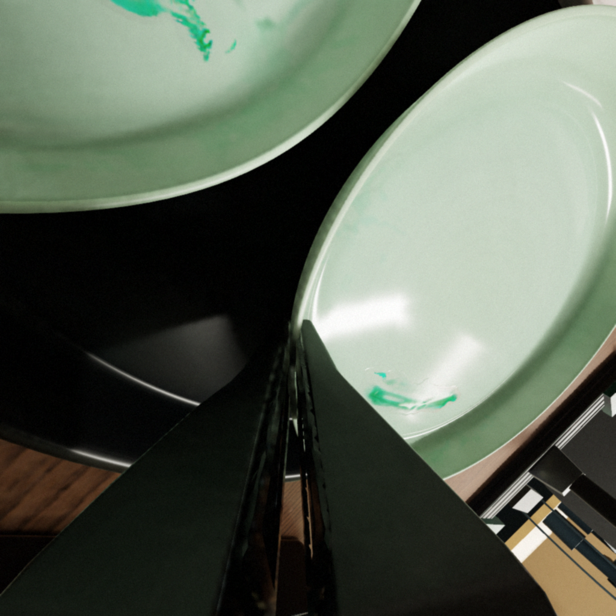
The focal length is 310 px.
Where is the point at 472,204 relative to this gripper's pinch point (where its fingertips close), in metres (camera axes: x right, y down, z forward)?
(0.064, -0.046, 0.010)

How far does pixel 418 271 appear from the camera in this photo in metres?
0.114

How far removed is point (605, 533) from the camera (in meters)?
0.924

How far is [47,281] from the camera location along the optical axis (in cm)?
8.1

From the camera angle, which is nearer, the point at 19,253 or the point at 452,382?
the point at 19,253

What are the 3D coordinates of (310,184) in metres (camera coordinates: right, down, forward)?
(0.001, -0.040, 0.100)

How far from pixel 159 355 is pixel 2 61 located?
0.256 feet

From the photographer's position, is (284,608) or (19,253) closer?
(19,253)

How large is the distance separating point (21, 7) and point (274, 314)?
0.301 ft

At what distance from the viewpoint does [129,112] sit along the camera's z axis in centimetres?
6.5

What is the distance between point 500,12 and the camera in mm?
102

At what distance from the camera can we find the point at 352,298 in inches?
4.23

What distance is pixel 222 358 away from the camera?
11.7 centimetres

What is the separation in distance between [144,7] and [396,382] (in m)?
0.140

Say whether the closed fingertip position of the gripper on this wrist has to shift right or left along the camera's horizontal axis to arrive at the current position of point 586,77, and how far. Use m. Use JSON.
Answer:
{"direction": "right", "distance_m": 0.097}

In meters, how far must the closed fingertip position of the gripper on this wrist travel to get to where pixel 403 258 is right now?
0.047

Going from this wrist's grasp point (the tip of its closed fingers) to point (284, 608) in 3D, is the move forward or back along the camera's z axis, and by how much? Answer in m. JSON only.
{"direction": "forward", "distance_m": 0.061}

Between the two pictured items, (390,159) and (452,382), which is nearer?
(390,159)

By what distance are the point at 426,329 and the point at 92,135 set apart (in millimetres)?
124

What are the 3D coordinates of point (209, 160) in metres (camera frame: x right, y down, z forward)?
(-0.021, -0.031, 0.066)

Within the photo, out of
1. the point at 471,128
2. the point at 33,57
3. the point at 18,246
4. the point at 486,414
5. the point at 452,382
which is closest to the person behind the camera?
the point at 33,57

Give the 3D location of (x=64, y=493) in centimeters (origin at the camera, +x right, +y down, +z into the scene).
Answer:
(-9.3, 7.1, 11.7)

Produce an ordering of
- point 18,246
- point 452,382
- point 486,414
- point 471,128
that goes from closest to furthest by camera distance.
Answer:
point 18,246 → point 471,128 → point 452,382 → point 486,414

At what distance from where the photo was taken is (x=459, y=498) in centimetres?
3.7

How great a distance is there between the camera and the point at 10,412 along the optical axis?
7.2 centimetres

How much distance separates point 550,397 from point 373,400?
0.114m

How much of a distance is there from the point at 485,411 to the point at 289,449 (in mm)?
119
